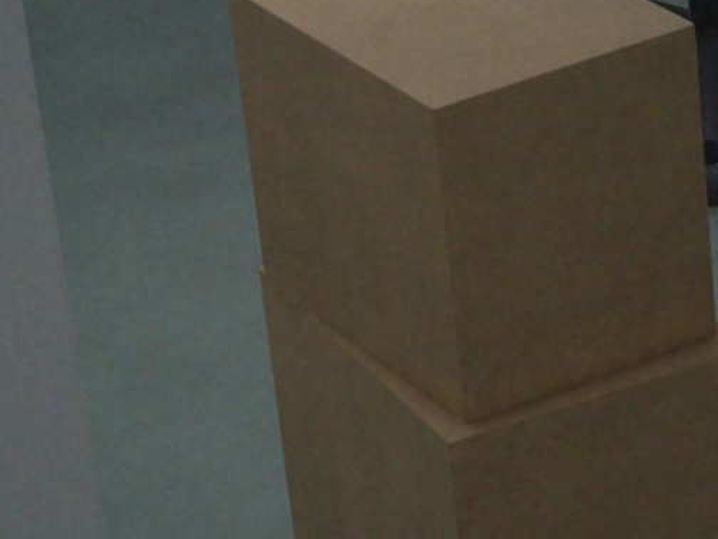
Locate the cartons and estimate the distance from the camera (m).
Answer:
(530, 501), 3.609 m

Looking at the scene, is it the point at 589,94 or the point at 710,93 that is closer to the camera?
the point at 589,94

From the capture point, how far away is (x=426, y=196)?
3.498 meters

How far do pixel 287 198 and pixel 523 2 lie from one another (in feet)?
1.060

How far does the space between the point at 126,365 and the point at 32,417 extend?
93.95 inches

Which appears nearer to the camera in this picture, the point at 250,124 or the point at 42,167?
the point at 42,167

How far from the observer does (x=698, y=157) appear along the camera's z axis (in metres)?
3.599

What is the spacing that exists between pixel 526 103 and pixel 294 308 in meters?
0.468

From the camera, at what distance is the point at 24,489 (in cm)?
241.2

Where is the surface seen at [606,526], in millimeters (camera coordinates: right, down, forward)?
(233, 243, 3657)

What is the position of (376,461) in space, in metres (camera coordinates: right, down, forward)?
(0.017, 0.185, 3.746)

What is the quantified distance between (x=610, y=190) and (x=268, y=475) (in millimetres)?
1035

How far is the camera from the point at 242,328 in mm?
4837

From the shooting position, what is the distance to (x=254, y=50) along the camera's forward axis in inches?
147.28

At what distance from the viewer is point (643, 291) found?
11.878ft

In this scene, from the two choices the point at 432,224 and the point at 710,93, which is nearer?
the point at 432,224

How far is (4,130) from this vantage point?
231.7 cm

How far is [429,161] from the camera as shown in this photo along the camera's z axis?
11.388ft
